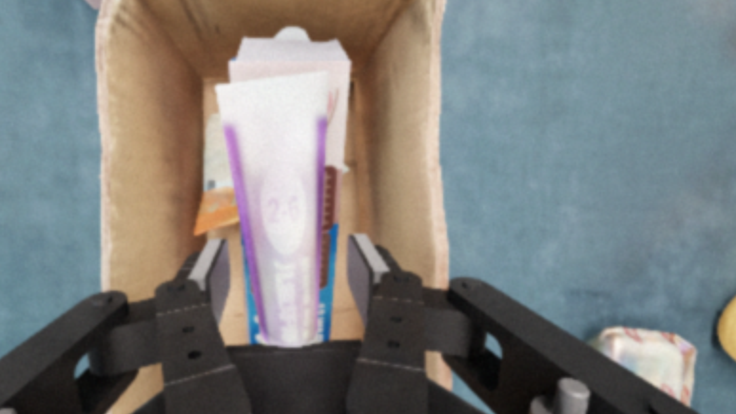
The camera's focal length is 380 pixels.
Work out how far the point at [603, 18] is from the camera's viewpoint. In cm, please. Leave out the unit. 35.6
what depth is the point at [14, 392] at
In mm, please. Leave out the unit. 61
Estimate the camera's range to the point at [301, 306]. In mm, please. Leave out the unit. 194
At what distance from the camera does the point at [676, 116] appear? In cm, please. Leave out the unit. 37.5
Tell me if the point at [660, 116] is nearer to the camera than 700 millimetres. Yep
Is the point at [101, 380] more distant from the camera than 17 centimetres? Nope
